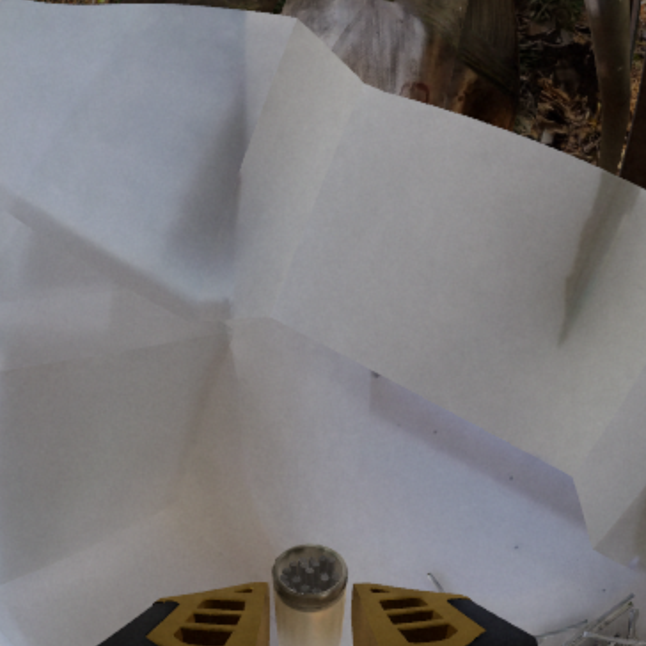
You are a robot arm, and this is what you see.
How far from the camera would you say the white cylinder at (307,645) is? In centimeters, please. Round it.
11
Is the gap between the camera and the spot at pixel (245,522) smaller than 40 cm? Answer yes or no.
yes
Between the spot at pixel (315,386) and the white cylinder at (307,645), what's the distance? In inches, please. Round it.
5
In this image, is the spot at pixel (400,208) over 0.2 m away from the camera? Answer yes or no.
no
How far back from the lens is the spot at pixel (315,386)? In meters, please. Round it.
0.21
